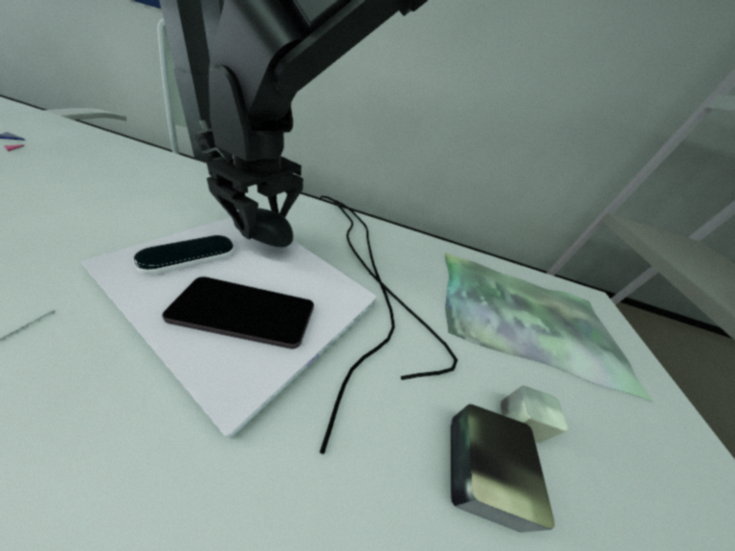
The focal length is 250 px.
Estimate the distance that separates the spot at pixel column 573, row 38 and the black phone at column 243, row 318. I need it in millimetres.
1967
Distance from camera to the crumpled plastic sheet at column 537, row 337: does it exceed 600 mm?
no
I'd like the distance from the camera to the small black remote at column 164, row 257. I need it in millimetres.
329
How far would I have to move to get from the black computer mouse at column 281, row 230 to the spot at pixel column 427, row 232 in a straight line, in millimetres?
1840
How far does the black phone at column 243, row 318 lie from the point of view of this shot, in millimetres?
294
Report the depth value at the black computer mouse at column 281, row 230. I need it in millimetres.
367
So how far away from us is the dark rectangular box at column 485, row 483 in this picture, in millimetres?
206
